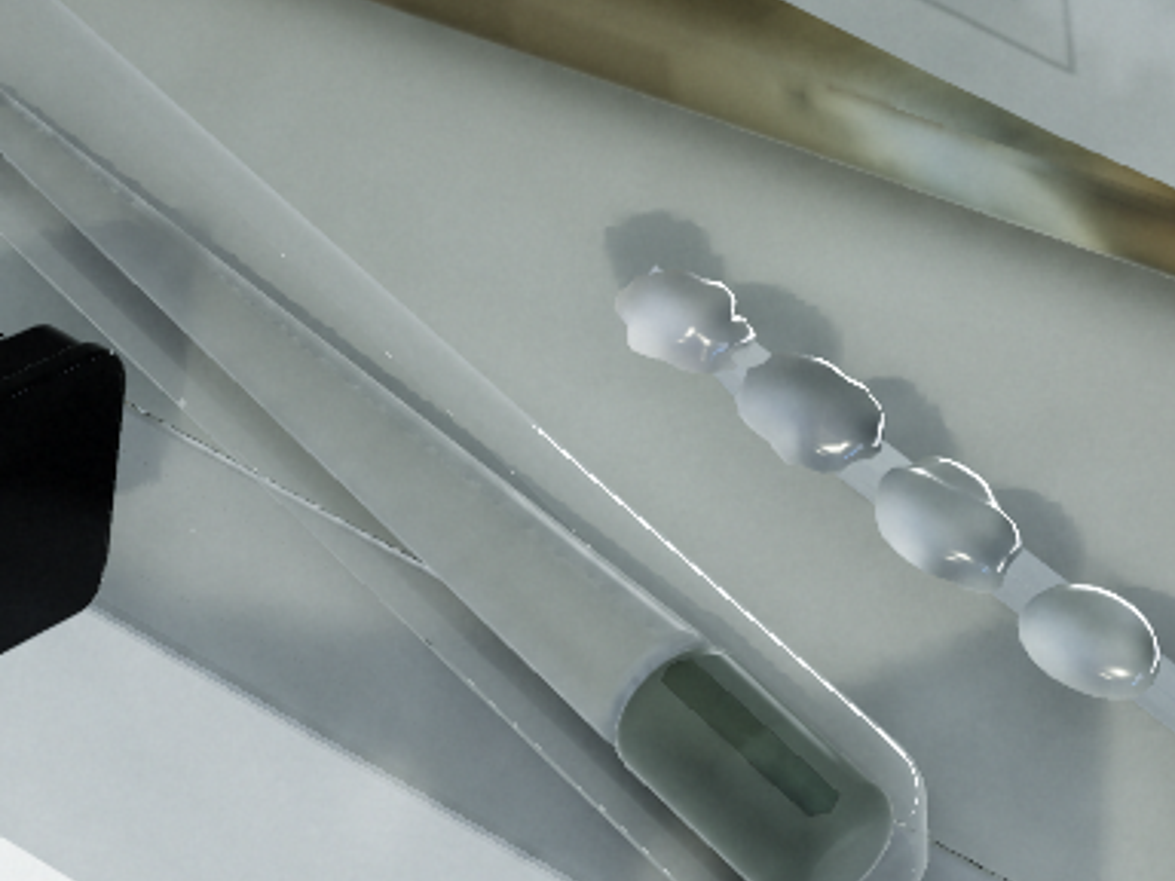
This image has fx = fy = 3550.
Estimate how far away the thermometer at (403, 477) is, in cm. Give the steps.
Physical size: about 2.0 cm
Opposite edges: (331, 553), (492, 385)
Size in pixels = sqrt((492 - 331)^2 + (553 - 385)^2) = 233 px
Depth = focal length * physical size / size in pixels = 3550 * 2.0 / 233 = 30.5 cm
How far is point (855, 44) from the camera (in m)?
0.326
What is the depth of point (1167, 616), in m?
0.299
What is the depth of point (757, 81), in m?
0.328
